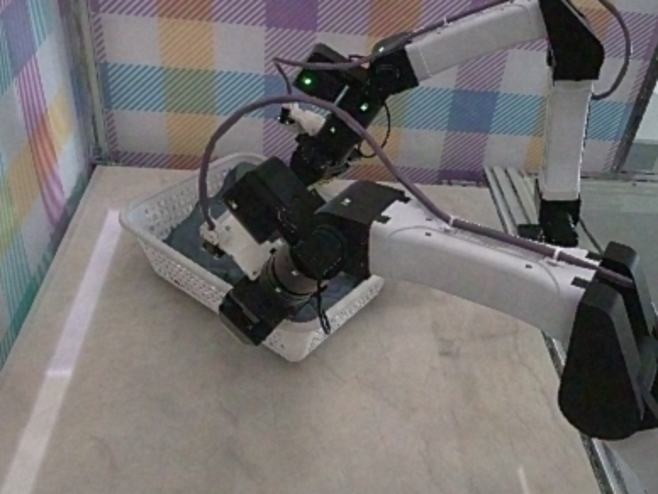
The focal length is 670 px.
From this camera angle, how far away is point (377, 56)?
2.828 feet

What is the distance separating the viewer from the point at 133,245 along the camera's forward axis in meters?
1.06

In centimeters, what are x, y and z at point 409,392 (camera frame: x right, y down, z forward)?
(10.7, 18.9, 86.9)

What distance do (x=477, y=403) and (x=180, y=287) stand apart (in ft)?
1.46

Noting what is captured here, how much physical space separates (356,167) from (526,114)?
350 mm

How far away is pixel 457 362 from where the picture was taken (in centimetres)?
91.5

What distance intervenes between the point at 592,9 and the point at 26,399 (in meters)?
1.06

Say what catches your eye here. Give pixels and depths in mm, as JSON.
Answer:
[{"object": "white plastic basket", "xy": [184, 265], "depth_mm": 876}]

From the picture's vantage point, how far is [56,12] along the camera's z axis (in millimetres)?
1062

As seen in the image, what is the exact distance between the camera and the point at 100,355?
0.89 metres

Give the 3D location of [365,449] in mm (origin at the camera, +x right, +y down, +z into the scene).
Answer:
(46, 238, 800)

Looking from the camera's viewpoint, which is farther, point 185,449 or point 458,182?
point 458,182

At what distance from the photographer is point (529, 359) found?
92.7cm

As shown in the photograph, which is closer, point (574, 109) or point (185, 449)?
point (185, 449)

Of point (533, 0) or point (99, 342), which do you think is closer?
point (533, 0)

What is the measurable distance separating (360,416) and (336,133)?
0.40 m

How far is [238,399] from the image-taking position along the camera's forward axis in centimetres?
84.7

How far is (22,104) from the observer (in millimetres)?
949
